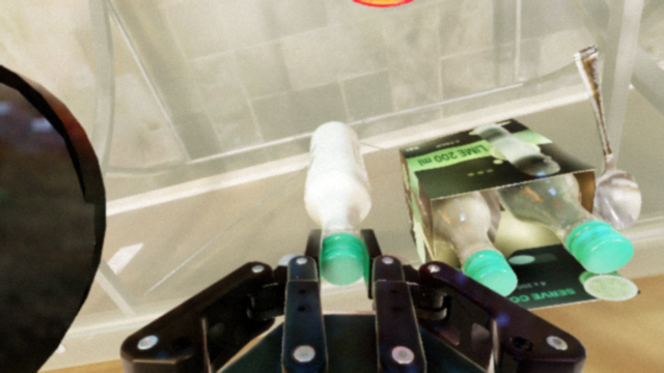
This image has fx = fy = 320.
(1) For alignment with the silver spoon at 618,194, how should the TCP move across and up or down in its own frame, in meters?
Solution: 0.296 m right, 0.015 m down
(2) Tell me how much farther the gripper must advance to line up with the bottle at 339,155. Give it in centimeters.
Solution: 6.2 cm
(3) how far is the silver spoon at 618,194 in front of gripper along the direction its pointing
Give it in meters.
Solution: 0.153 m
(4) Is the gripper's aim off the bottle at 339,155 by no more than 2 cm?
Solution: no
